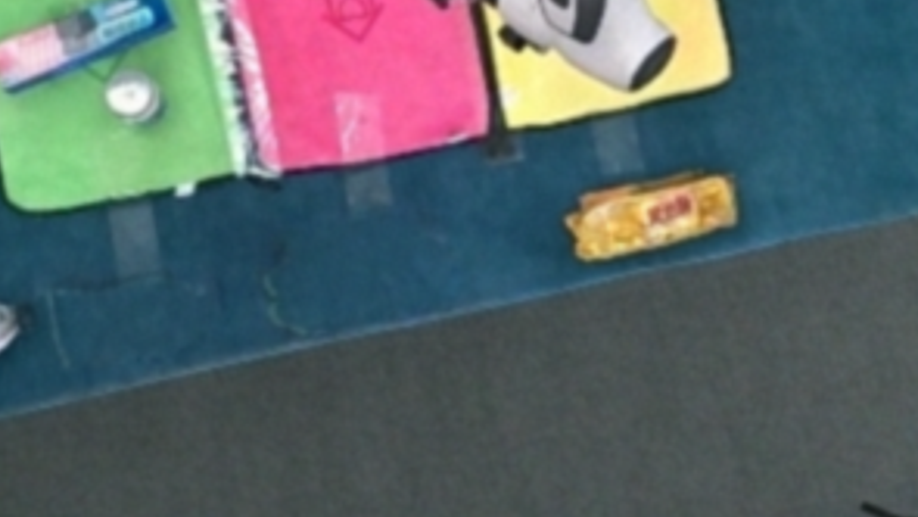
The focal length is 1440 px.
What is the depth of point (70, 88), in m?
1.709
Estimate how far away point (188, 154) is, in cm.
170.1
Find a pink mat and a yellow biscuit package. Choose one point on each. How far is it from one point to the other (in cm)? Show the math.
Pink mat: pixel (365, 51), depth ≈ 172.6 cm
Yellow biscuit package: pixel (633, 228), depth ≈ 163.7 cm
Offset in the image plane ≈ 36.9 cm
Depth offset = 172.6 - 163.7 = 8.9 cm
Distance = sqrt(offset in the image plane^2 + depth offset^2) = sqrt(36.9^2 + 8.9^2) = 38.0 cm
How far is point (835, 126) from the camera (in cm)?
173.1
